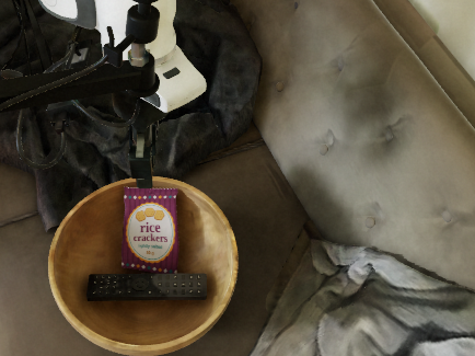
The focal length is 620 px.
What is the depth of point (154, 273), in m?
1.04
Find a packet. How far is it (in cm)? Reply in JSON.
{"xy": [143, 250], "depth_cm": 100.5}
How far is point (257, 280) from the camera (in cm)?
106.8
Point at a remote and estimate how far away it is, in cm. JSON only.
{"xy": [159, 282], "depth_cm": 98.1}
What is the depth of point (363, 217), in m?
1.08
